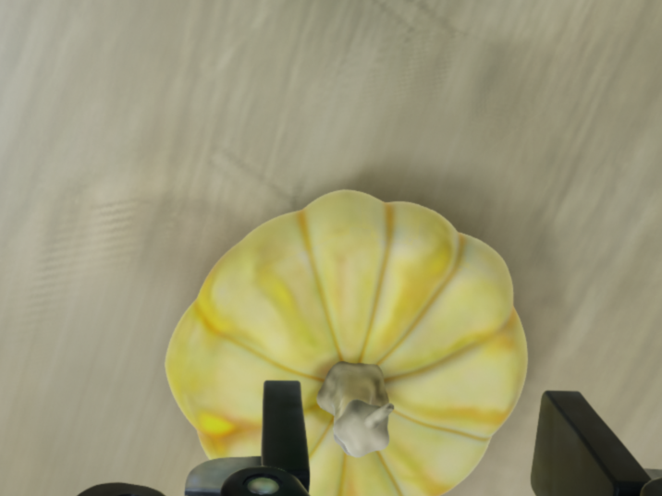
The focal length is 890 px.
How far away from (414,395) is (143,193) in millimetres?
133

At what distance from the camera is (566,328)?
372mm

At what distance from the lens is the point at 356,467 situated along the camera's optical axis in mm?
310

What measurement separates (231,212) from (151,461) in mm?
116

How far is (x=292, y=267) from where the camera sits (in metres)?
0.296

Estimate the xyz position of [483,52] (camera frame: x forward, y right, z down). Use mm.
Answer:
(341, 57, -74)

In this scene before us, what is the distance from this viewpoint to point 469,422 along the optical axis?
0.312 meters

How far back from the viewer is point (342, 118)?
0.345m

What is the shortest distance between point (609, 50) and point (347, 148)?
0.105 m

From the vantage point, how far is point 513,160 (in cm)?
35.2

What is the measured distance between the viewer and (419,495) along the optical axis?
320 mm

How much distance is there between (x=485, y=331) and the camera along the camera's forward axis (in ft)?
0.999

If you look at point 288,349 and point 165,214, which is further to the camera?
point 165,214

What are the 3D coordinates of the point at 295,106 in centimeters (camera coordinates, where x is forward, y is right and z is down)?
(34.2, -1.4, -5.4)

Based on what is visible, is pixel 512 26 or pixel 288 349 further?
pixel 512 26

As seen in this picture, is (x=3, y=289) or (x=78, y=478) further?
(x=78, y=478)

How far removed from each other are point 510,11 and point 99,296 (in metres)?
0.195
